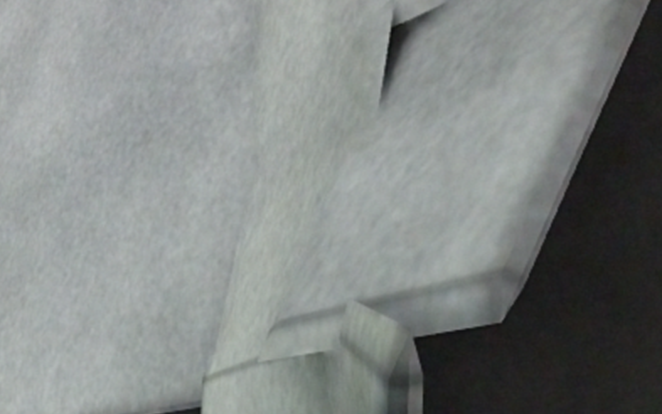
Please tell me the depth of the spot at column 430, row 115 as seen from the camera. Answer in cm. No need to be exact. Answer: 14 centimeters
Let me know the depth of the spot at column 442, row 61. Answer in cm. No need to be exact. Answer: 15 centimeters
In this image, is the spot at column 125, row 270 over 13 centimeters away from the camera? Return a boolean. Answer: True
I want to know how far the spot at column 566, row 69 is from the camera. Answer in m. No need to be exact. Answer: 0.11 meters
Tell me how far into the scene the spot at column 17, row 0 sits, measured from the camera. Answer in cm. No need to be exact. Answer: 36 centimeters
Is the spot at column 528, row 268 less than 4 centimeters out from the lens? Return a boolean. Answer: False
